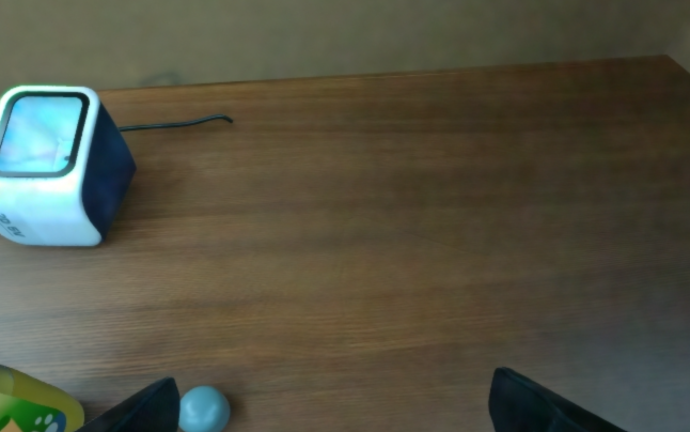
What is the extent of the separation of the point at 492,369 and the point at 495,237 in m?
0.128

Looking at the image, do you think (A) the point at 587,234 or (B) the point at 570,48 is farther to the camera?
(B) the point at 570,48

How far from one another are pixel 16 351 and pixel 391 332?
0.942ft

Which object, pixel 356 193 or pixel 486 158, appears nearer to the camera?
pixel 356 193

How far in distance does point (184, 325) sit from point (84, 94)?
222 mm

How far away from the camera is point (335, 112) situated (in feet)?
1.575

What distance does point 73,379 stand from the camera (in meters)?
0.260

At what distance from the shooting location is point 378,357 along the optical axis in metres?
0.271

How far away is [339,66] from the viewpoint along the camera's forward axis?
53.7 cm

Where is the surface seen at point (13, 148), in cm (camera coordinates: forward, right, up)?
(33.1, -28.4, 5.5)

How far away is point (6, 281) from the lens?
12.43 inches

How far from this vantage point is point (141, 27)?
1.548ft

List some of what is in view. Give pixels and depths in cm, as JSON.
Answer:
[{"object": "white wedge-shaped gadget", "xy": [81, 173], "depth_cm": 31.2}]

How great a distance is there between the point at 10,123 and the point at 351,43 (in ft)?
1.234

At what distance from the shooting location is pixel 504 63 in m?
0.564

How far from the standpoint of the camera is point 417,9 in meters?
0.495

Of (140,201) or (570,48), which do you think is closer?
(140,201)

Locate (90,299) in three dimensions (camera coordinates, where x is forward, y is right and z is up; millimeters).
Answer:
(304, -211, -72)
